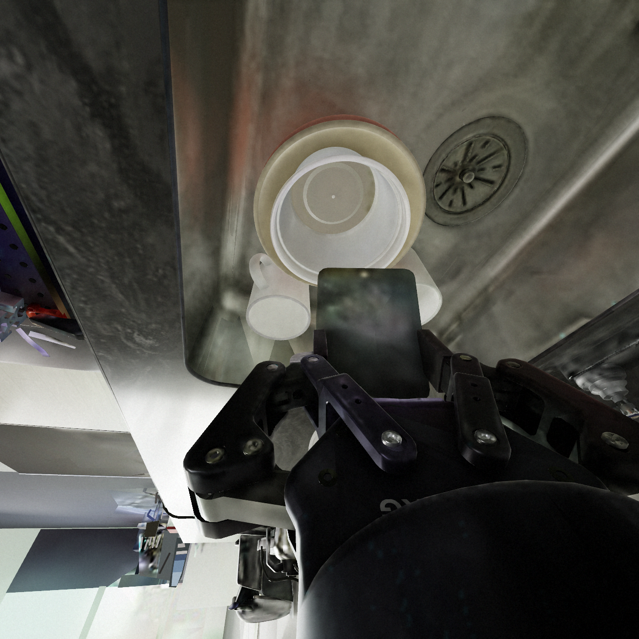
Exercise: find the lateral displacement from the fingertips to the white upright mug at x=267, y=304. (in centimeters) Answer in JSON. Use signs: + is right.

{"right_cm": -10.5}

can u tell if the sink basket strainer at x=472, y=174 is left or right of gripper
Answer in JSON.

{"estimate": "right"}

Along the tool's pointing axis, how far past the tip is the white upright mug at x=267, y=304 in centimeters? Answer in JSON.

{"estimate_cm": 20.6}

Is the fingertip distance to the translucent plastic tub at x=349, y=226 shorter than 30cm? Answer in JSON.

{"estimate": true}

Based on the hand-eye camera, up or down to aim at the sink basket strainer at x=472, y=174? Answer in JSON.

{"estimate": "up"}

